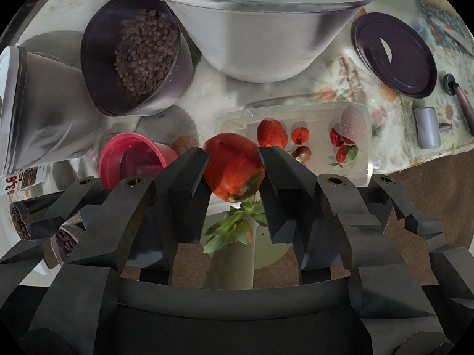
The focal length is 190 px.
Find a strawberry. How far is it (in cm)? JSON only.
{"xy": [231, 178], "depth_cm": 9.1}
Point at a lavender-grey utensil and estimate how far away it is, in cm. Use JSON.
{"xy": [427, 121], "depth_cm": 16.3}
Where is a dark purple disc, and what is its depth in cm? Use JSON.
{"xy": [407, 49], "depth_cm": 16.7}
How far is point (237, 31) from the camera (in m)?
0.099
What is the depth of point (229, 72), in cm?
20.3
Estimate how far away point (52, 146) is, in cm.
17.4
